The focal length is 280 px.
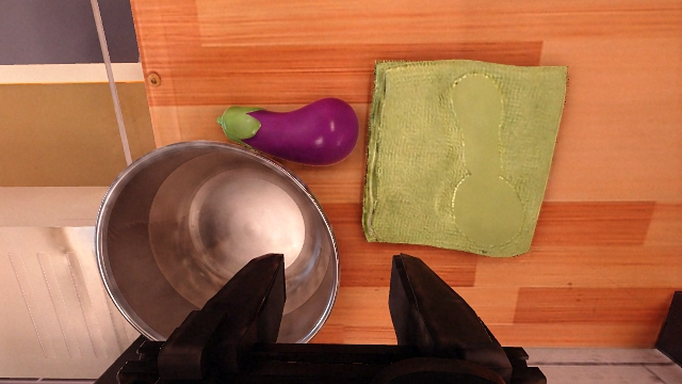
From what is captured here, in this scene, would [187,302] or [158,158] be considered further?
[187,302]

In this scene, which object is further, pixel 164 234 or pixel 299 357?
pixel 164 234

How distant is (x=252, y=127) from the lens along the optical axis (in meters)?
0.150

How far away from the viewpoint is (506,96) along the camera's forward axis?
14.7 cm

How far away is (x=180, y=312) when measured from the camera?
0.162 metres

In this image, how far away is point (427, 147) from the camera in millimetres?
155

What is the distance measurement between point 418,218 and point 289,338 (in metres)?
0.100

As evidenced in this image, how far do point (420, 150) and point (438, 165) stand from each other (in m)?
0.014

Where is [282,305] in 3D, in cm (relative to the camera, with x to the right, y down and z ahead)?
(-2.2, 4.4, 10.7)

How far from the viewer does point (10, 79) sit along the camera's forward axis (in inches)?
9.22

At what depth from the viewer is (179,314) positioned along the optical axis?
161mm

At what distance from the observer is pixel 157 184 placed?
0.147 meters

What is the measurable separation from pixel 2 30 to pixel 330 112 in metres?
0.967

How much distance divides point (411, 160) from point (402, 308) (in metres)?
0.092

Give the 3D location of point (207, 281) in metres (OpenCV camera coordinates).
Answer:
(-0.089, 0.059, 0.183)

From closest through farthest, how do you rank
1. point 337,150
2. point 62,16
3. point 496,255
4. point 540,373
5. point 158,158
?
point 540,373 < point 158,158 < point 337,150 < point 496,255 < point 62,16

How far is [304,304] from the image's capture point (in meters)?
0.168
